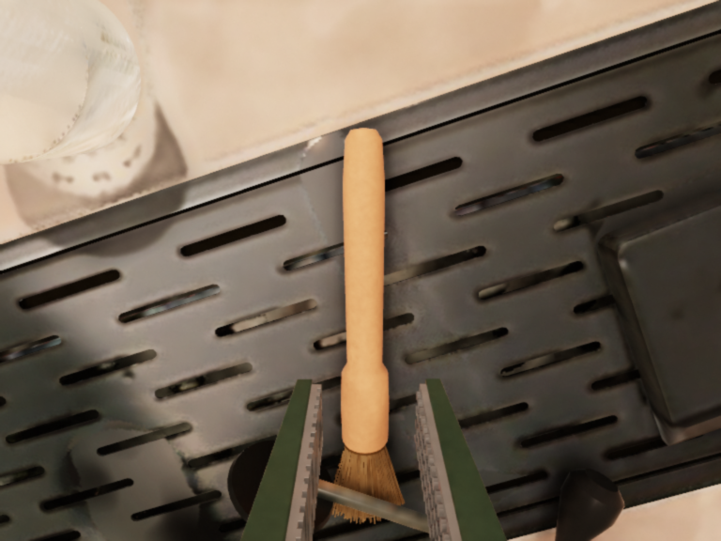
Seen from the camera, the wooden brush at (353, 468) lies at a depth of 20.4cm.
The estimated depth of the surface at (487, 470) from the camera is 22.4cm.
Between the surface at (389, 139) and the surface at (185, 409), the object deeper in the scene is the surface at (185, 409).
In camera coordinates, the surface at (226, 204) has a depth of 19.5cm.
